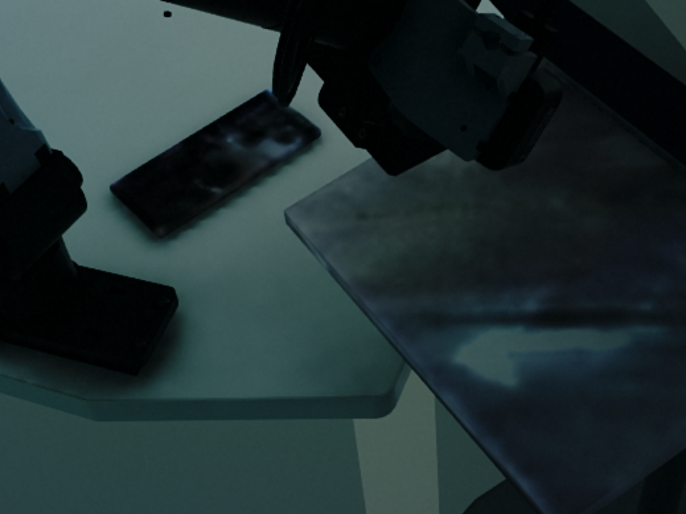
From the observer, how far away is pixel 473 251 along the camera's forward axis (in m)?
0.72

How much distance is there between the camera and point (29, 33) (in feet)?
3.65

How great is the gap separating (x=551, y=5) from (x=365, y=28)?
0.08 meters

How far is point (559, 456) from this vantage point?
2.068 feet

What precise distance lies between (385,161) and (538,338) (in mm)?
184

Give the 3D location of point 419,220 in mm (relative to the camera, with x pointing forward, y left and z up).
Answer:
(748, -49, 24)

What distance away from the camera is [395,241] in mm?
740

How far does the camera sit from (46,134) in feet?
3.35

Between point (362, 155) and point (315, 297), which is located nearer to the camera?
point (315, 297)

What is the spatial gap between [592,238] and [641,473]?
6.17 inches

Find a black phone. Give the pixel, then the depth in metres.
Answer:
(231, 152), 0.972 metres

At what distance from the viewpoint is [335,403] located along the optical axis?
0.82 metres

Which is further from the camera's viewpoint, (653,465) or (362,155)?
(362,155)

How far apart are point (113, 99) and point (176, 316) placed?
0.852ft

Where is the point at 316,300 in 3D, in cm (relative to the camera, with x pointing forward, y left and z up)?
(87.7, 2.0, -3.3)

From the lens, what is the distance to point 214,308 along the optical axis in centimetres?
88.0

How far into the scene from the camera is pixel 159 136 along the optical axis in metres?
1.01
